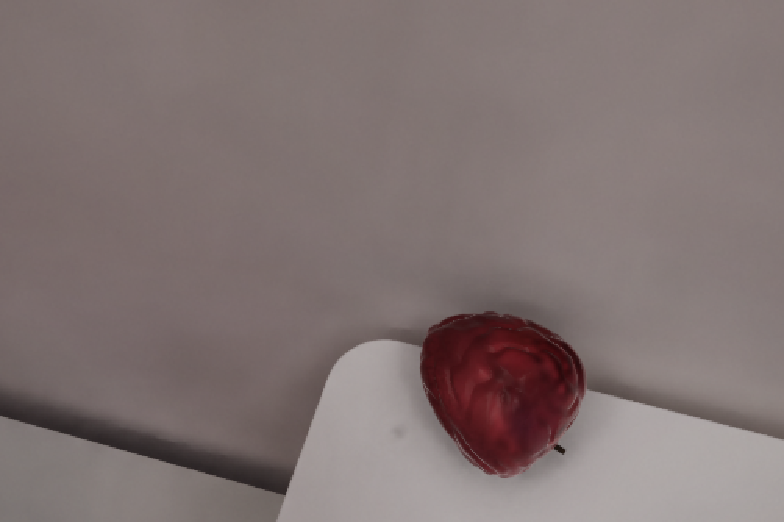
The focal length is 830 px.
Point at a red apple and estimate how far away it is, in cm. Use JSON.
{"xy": [484, 389], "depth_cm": 33.6}
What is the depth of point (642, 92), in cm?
27.0
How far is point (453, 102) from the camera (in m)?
0.30
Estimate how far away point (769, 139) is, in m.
0.27
